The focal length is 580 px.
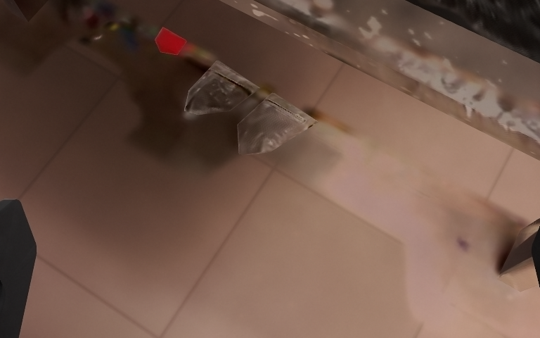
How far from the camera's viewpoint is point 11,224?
10.4cm

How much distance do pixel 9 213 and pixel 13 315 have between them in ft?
0.061

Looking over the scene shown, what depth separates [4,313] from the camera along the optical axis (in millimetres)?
101

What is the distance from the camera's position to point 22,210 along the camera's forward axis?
4.27 inches

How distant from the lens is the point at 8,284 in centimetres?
10.3

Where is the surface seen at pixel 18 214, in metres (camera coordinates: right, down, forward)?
(-0.047, 0.008, 0.107)

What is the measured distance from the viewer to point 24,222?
109mm

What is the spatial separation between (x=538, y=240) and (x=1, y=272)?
3.93 inches

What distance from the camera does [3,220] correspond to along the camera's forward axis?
10.1 centimetres

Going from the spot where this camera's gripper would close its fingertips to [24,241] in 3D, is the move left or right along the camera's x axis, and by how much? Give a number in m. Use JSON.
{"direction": "left", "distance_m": 0.050}

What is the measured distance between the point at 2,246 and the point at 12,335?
17 mm

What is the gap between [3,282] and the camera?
10.1cm

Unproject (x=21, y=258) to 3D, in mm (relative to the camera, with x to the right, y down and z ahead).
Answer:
(-47, 17, 108)

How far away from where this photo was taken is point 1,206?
102 mm

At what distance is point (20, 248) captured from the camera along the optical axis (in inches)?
4.24

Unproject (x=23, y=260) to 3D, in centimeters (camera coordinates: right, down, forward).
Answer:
(-4.7, 1.7, 10.9)

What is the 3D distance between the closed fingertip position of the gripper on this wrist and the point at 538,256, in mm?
50

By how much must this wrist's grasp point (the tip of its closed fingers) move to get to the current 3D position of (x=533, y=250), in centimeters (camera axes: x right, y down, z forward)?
(5.0, 0.6, 0.3)
